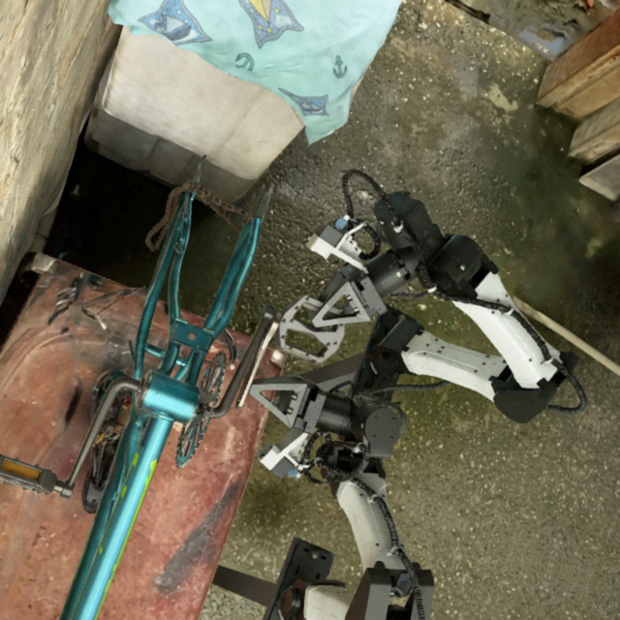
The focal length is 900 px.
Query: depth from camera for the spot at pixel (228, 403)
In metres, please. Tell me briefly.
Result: 1.27 meters or so.
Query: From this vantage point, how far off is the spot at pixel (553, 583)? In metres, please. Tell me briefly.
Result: Close to 2.75 meters.
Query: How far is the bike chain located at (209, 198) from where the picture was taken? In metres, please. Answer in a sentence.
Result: It's 1.46 meters away.
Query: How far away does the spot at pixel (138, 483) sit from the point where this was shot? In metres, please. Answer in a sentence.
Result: That's 1.22 meters.
